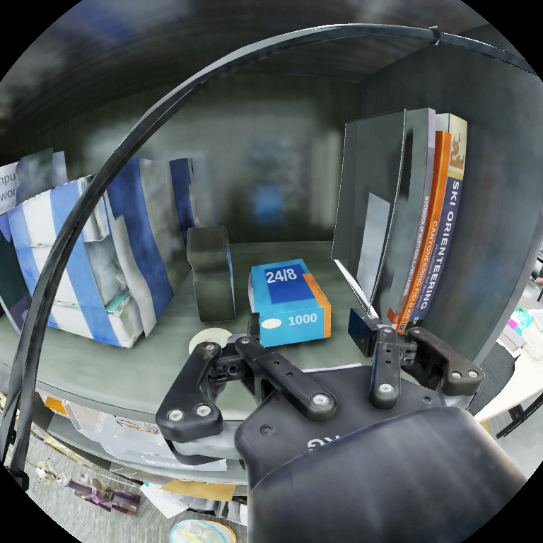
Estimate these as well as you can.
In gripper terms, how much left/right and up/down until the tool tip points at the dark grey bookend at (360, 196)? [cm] 9.2 to the right, 10.7 up
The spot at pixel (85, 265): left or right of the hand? left
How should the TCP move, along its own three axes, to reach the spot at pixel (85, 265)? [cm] 20.0 to the left, 4.3 up, 1.3 forward
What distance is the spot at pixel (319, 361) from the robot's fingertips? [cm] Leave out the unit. 6.2
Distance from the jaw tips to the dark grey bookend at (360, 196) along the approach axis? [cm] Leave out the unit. 11.3
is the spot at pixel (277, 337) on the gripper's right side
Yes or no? No
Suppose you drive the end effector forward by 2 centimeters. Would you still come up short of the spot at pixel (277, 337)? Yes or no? Yes
